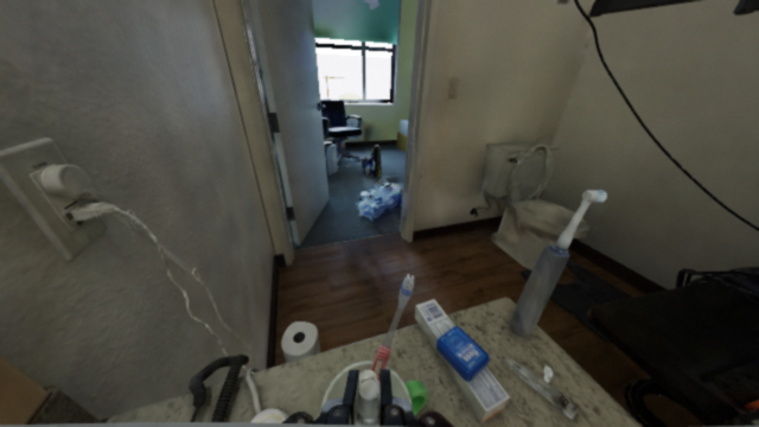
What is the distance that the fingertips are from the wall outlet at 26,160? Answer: Approximately 37.3cm.
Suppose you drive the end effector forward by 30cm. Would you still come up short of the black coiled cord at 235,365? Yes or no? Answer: No
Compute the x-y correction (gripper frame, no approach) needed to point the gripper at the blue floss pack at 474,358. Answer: To center the blue floss pack at 474,358 on the tool axis, the gripper moves 11.7cm right and 3.6cm down.
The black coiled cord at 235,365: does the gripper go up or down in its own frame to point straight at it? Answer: In the gripper frame, the vertical direction toward the black coiled cord at 235,365 is down.
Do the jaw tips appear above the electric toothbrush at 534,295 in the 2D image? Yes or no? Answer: No.
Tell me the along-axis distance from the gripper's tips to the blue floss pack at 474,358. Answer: 10.4cm along the approach axis.
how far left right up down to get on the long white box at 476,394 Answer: Move 11.1cm right and 6.6cm down.
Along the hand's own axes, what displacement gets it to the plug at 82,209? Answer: Move the gripper 31.4cm left, 13.4cm up and 7.4cm forward.
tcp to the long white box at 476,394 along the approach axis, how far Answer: 9.0cm along the approach axis.
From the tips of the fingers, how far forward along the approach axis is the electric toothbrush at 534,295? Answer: Still 13.7cm.
